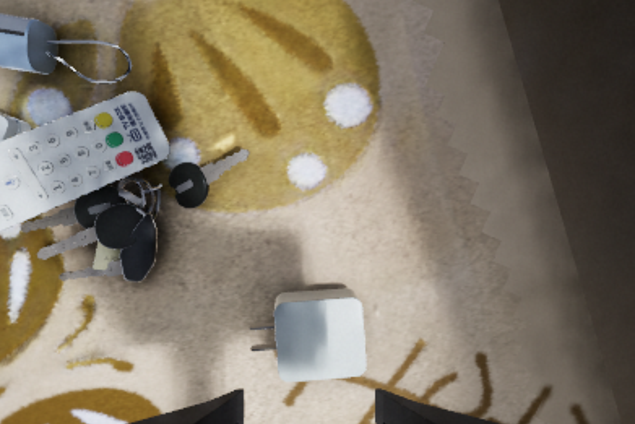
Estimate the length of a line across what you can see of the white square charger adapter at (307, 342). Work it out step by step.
True size ≈ 4.9 cm
Edge pixels: (304, 291), (310, 379)
Size in pixels = √((310 − 304)² + (379 − 291)²) = 88 px
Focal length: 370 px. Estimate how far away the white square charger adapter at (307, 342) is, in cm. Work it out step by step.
Depth = focal length × true size ÷ size in pixels = 370 × 4.9 ÷ 88 = 20.6 cm
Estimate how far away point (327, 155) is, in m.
0.237
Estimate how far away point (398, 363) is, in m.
0.238
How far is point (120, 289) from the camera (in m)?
0.232
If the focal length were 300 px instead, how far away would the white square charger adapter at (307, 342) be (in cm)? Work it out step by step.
Depth = focal length × true size ÷ size in pixels = 300 × 4.9 ÷ 88 = 16.7 cm
